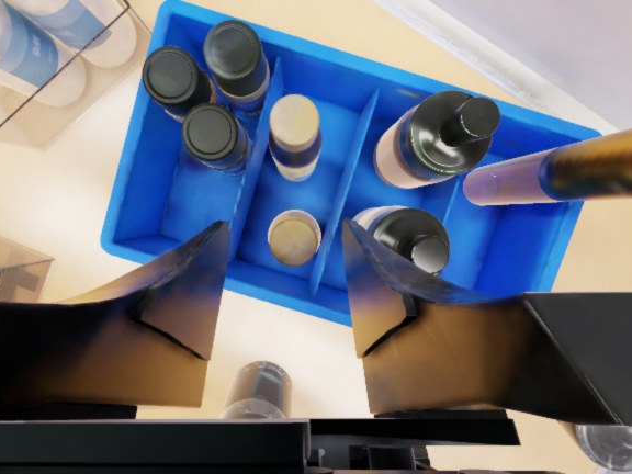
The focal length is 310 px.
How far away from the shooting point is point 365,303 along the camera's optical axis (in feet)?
0.345

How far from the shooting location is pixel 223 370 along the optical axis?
0.329m

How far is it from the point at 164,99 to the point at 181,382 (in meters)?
0.187

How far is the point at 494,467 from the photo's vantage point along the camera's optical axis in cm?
35.5

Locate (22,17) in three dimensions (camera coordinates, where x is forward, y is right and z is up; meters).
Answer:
(0.225, -0.229, 0.171)

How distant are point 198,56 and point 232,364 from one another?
31.0 cm

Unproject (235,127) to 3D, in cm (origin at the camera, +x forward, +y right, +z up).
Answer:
(20.7, -5.6, 7.4)

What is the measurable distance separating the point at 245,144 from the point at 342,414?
0.972ft

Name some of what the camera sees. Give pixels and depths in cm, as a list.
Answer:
- pinkish-purple bottle [525, 172]: 23.6 cm

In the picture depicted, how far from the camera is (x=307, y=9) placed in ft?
1.006

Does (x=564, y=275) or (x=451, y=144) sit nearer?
(x=451, y=144)

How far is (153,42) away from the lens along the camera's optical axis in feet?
0.724

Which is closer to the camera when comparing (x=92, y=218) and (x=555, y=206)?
(x=555, y=206)

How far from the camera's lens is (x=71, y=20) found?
22.3 cm

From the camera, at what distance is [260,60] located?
0.208 m

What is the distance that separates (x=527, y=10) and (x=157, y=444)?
39.0cm

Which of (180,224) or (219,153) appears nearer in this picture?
(219,153)

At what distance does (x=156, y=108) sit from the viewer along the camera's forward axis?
23.7 cm
